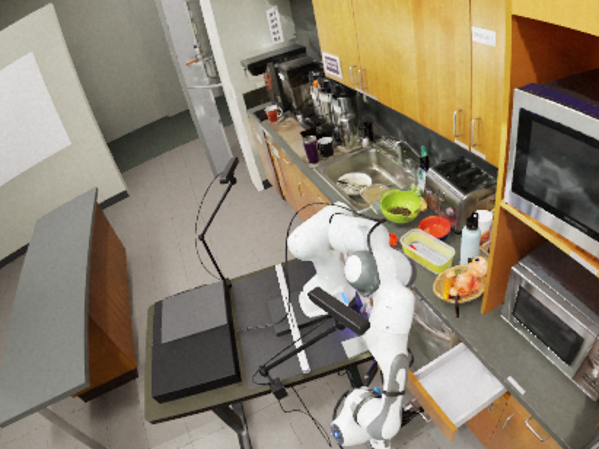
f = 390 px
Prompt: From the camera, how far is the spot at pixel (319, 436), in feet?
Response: 6.2 feet

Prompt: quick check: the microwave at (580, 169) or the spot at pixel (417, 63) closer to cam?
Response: The microwave at (580, 169)

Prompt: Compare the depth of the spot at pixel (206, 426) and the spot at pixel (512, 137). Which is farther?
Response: The spot at pixel (206, 426)

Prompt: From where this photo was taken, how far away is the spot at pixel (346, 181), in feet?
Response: 7.6 feet

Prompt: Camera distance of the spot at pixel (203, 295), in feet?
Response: 5.2 feet

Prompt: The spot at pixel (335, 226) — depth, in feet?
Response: 3.8 feet

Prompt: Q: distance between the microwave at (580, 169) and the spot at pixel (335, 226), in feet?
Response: 2.3 feet

